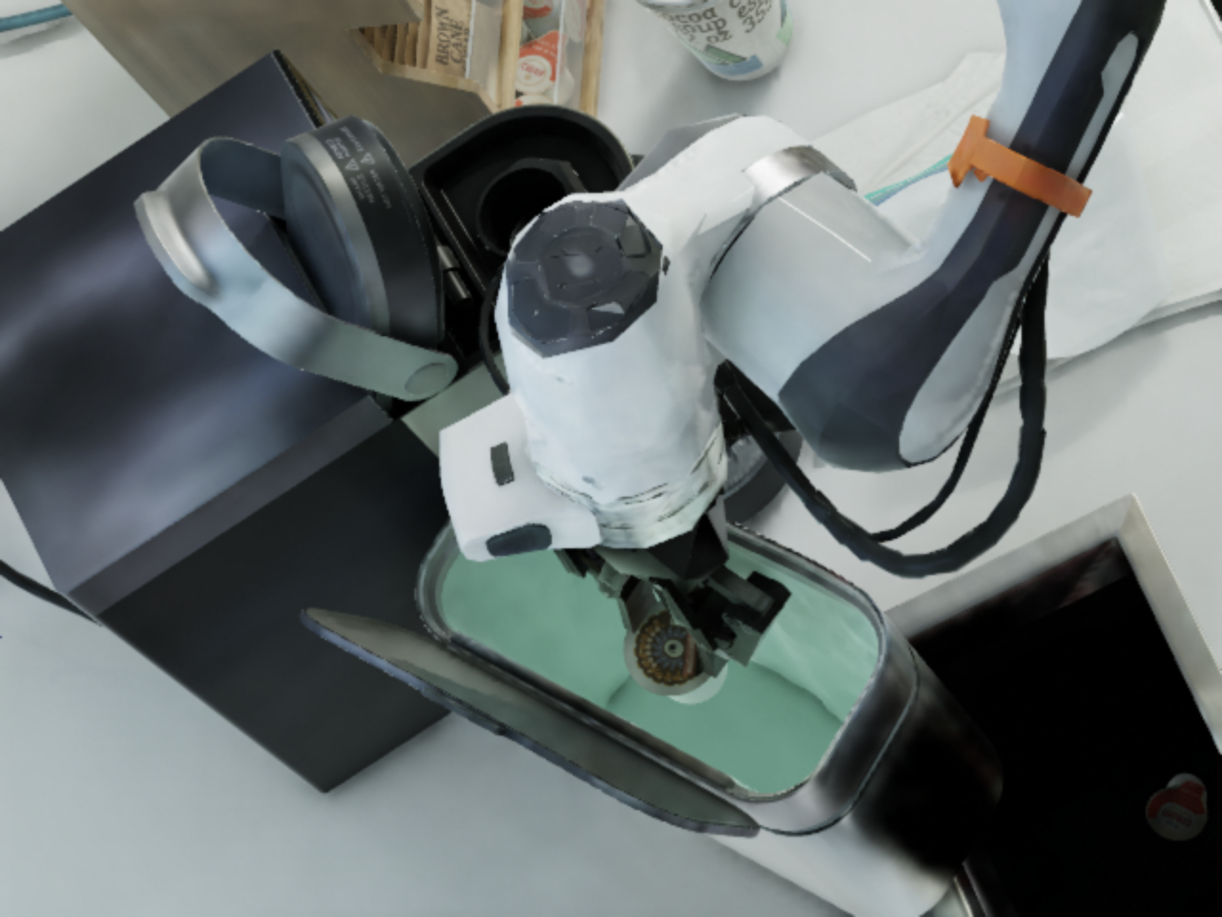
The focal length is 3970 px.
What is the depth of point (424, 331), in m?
1.879
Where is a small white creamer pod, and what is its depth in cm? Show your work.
Pixel: (1184, 822)
Edge pixels: (1176, 775), (1176, 840)
Size in the image = 840 − 775 = 65 px
Physical size ≈ 3.8 cm
Depth = focal length × physical size / size in the image = 3970 × 3.8 / 65 = 232.1 cm
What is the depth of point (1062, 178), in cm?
167.0
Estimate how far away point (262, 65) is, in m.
1.982
